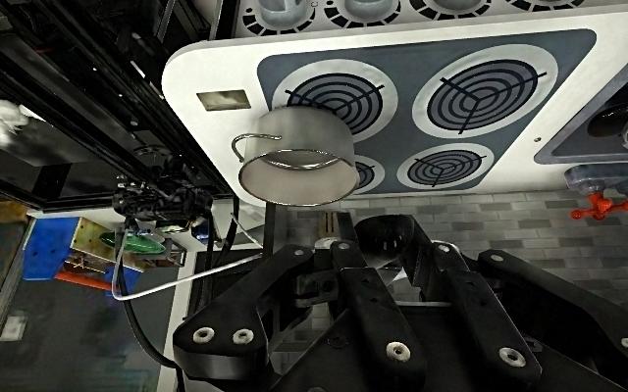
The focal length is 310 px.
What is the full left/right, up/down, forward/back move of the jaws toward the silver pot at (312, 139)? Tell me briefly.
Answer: Approximately 34 mm left, 31 mm up and 113 mm forward.
